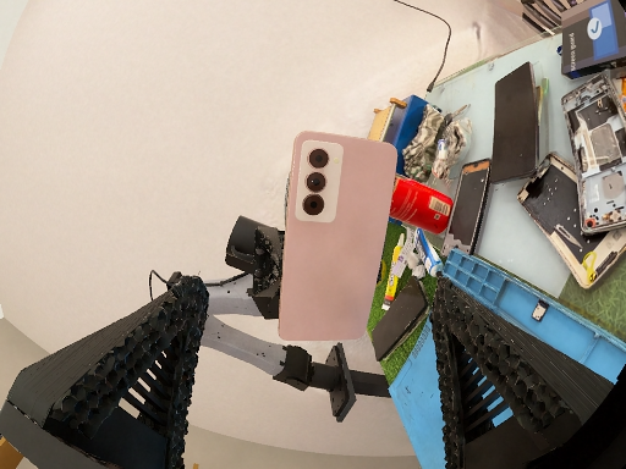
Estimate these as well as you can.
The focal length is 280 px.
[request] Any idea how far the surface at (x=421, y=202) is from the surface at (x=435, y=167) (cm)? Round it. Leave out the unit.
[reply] 11
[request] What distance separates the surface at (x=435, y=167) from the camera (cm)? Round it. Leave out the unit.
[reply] 44
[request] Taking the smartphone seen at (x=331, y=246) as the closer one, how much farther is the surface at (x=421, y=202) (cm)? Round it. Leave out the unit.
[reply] 19
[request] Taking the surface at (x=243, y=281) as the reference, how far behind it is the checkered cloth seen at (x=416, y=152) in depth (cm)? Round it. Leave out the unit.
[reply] 8
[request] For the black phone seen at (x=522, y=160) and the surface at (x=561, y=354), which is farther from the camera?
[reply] black phone seen at (x=522, y=160)
